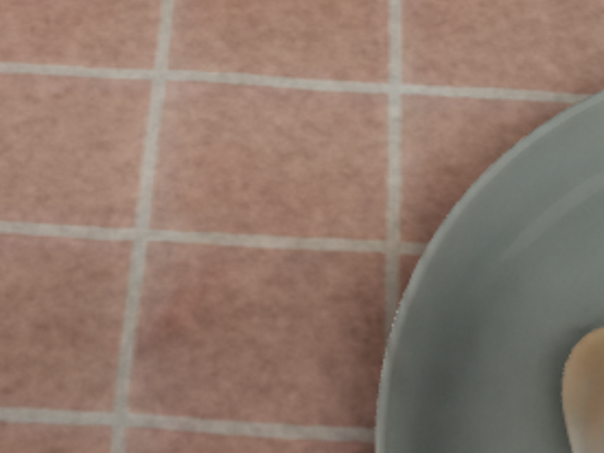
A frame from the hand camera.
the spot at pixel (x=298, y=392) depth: 28.4 cm.
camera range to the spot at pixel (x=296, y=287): 29.7 cm.
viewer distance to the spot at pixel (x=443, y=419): 27.6 cm.
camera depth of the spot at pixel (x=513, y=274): 29.5 cm.
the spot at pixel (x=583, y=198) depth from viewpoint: 30.4 cm.
